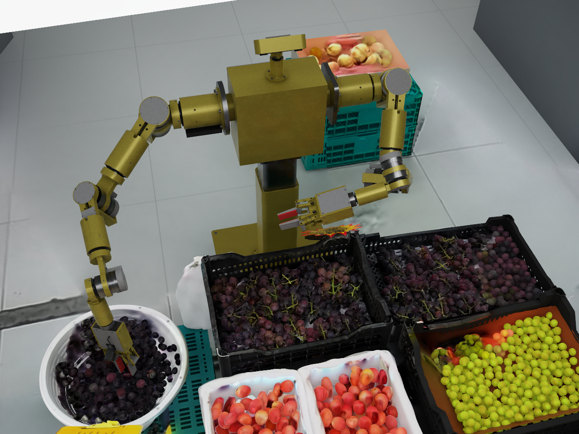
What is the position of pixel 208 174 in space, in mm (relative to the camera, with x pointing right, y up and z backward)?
(-451, 237, -3529)

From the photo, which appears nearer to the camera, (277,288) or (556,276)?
(277,288)

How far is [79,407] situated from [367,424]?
86.2cm

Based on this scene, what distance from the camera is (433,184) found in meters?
3.511

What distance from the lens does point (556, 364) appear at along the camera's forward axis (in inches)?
75.29

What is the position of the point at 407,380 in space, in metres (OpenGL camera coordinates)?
(0.358, -0.497, -1.934)

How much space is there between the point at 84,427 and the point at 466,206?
2.352m

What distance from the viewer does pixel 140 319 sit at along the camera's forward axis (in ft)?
6.968

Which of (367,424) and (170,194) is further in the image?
(170,194)

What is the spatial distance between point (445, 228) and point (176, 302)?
133.2cm

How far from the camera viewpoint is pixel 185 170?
3545mm

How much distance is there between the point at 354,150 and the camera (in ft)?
11.587

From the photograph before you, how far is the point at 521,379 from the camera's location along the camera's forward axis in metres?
1.873

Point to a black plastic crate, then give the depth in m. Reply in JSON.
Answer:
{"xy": [289, 354], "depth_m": 1.925}

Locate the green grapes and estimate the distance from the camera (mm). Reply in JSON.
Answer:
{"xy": [517, 408], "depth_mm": 1803}

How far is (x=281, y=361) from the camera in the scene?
6.379 feet

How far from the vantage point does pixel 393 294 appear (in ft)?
6.869

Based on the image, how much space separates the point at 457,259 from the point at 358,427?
700mm

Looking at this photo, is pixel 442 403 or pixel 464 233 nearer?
pixel 442 403
